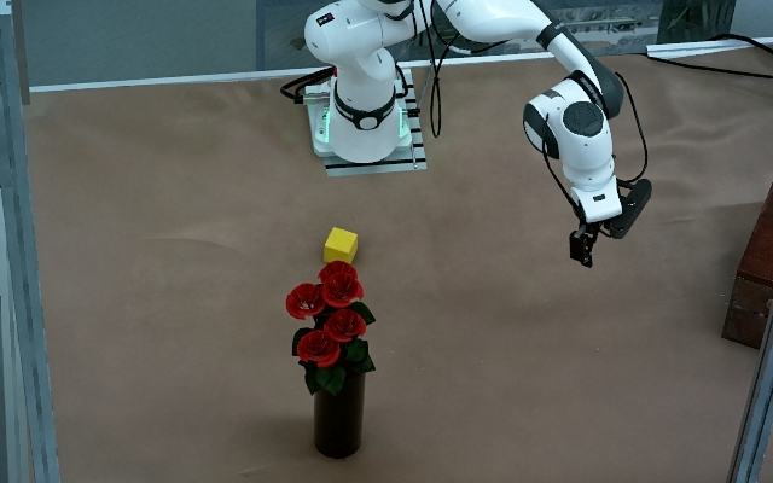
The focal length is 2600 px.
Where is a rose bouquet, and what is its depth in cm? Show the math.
Location: (331, 353)
Edge pixels: (292, 345), (371, 314)
Apparent span = √((371 - 292)² + (345 - 314)²) = 85 px
Physical span ≈ 15.1 cm
Depth = focal length · physical span / apparent span = 2600 · 15.1 / 85 = 461.9 cm
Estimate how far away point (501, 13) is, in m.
4.460
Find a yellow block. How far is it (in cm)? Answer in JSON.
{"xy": [341, 239], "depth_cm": 495.9}
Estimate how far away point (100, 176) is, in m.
5.098
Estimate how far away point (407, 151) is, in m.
5.175
